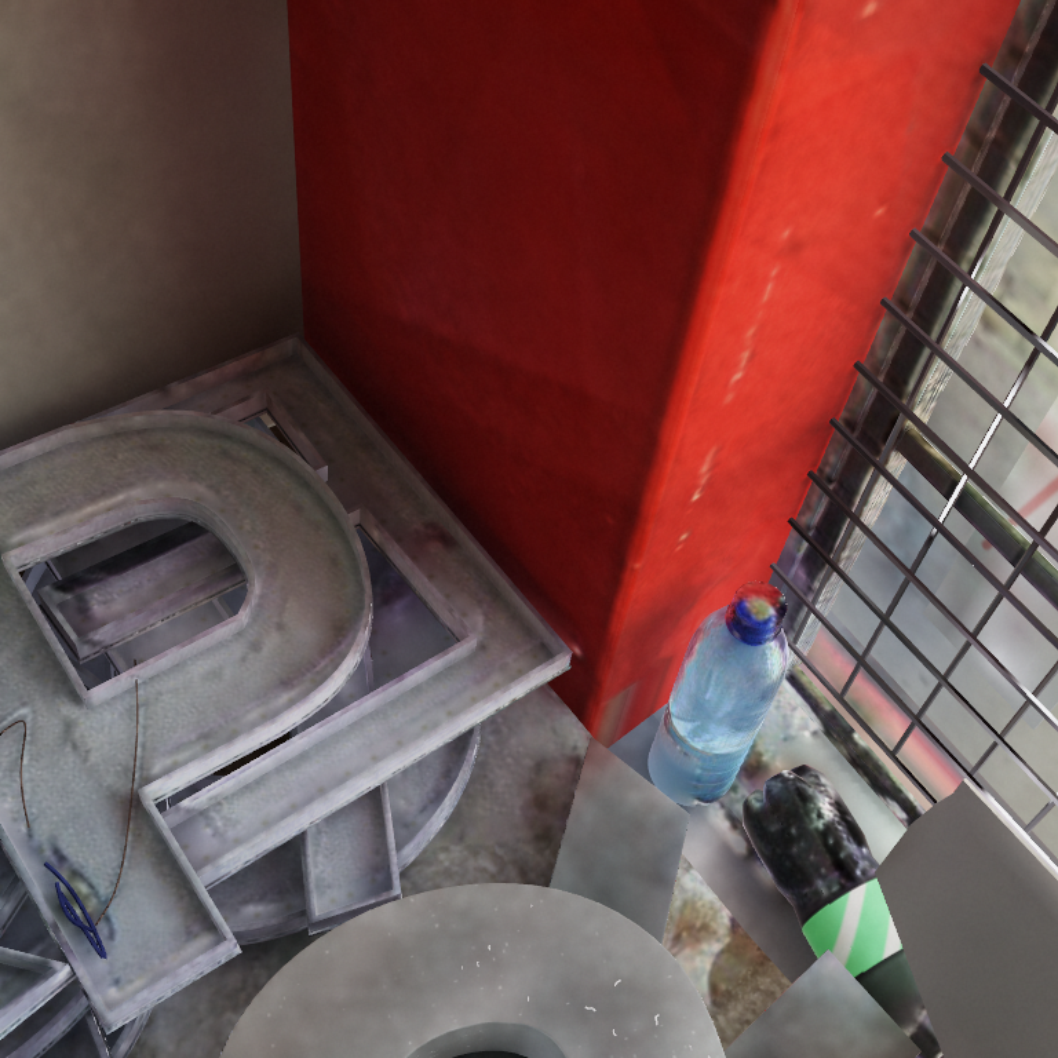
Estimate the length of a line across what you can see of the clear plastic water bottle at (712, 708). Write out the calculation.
Physical size ≈ 5.8 cm
Opposite edges: (672, 691), (758, 728)
Size in pixels = √((758 - 672)² + (728 - 691)²) = 94 px
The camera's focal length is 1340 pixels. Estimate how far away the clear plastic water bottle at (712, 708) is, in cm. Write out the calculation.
Distance = focal length · physical size / size in pixels = 1340 · 5.8 / 94 = 82.7 cm
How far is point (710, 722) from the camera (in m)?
0.802
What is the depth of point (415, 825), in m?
0.774
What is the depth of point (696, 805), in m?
0.892
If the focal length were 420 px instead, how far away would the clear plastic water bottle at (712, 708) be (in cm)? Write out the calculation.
Distance = focal length · physical size / size in pixels = 420 · 5.8 / 94 = 25.9 cm
